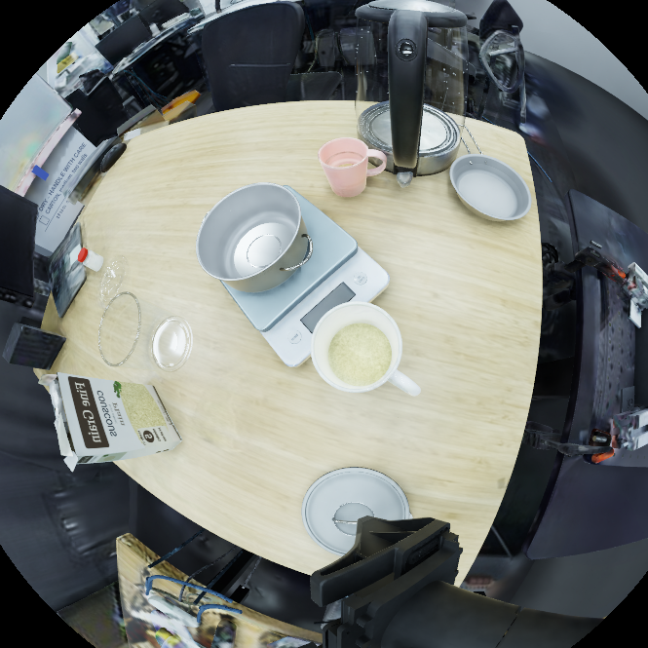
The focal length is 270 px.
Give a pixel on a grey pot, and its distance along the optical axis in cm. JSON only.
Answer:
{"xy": [238, 251], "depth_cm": 31.8}

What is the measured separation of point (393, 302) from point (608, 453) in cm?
35.3

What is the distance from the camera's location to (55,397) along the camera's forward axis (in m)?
0.169

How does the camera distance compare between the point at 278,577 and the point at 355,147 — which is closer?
the point at 355,147

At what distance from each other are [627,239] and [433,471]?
0.538 meters

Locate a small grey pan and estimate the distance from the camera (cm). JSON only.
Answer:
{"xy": [470, 173], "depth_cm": 31.9}

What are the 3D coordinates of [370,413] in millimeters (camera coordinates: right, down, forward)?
(49, 95, 274)

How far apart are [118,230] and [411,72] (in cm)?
58.7

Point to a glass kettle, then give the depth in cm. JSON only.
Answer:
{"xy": [423, 126], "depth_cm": 24.3}

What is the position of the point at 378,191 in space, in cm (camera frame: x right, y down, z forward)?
(7.3, -18.2, 33.7)

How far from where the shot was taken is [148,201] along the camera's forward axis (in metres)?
0.439

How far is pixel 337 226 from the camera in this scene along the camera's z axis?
0.989 feet

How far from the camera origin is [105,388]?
0.241 metres

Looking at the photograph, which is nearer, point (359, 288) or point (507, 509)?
point (359, 288)

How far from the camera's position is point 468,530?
217mm

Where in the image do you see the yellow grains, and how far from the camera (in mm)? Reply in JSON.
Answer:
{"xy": [362, 366], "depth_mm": 258}

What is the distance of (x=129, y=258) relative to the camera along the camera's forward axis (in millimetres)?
408

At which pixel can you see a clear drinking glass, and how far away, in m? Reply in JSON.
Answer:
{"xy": [140, 324], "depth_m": 0.239}

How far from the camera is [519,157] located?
0.313m

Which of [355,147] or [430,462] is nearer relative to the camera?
[430,462]

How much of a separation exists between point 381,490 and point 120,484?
1.603 m

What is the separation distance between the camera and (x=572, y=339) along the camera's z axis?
89.3cm
